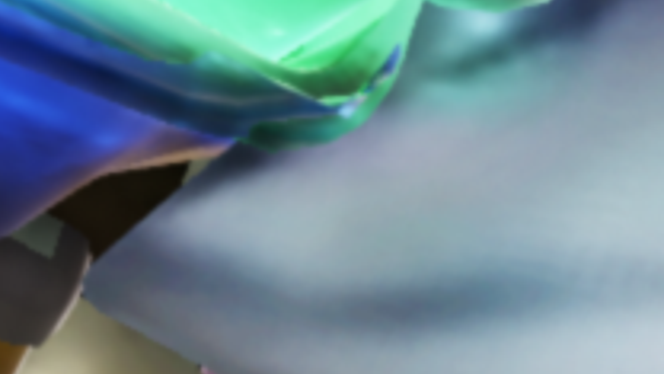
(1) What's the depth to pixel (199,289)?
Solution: about 321 mm
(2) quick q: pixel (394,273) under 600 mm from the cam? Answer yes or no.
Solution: yes
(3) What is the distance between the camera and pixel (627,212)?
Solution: about 308 mm
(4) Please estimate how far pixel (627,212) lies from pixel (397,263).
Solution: about 43 mm
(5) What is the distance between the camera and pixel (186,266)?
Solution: about 324 mm
